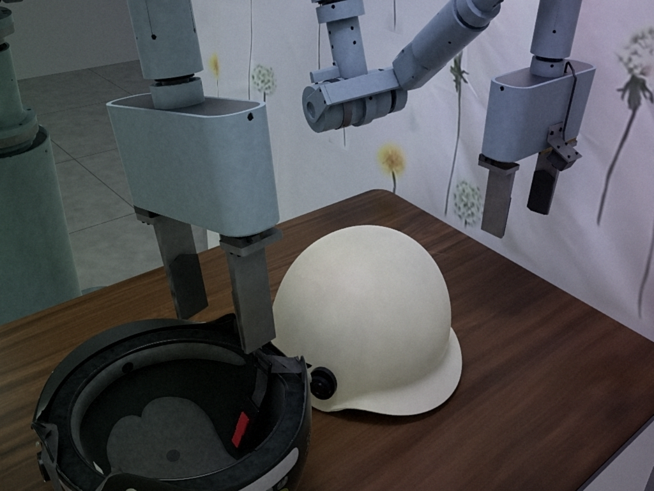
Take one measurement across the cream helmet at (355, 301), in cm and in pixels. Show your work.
Actual span ≈ 20.5 cm
Edge pixels: (340, 229), (380, 413)
Span in the image = √((380 − 340)² + (413 − 229)²) = 188 px
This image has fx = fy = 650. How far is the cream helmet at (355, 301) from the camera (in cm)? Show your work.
Depth = focal length × actual span / span in the image = 650 × 20.5 / 188 = 70.9 cm
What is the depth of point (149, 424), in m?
0.634
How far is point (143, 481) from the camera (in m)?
0.444
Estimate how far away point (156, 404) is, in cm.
64.5
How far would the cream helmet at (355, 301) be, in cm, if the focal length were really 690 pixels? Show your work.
Depth = focal length × actual span / span in the image = 690 × 20.5 / 188 = 75.2 cm
